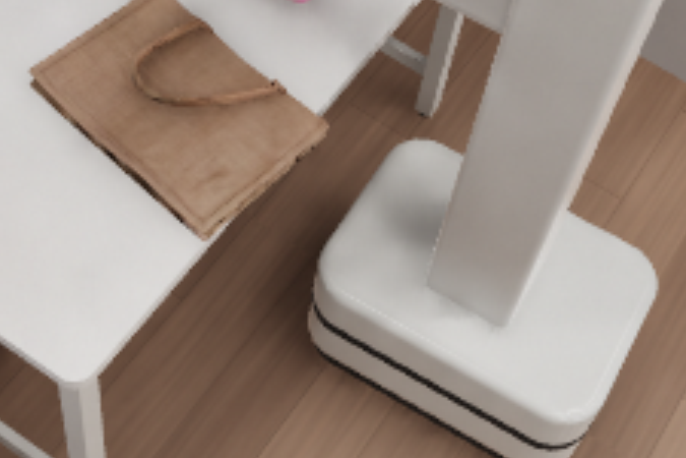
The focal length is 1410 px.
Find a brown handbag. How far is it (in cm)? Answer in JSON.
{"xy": [193, 141], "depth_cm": 203.5}
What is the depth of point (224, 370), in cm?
264.2
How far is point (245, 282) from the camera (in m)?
2.76
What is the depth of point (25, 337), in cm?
184.5
